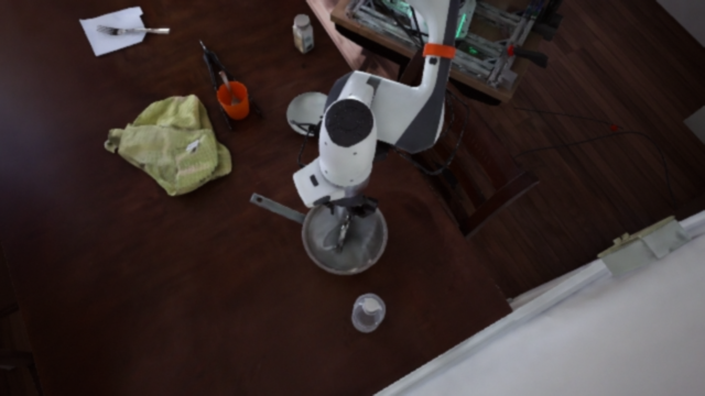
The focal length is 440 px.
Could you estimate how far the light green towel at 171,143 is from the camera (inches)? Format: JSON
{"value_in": 43.8}
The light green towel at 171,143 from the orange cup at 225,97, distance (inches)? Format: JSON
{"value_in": 7.4}
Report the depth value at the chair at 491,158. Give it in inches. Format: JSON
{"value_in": 39.7}
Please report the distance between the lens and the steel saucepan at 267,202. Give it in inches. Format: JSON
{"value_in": 39.5}
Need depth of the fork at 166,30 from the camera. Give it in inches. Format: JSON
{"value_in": 51.6}
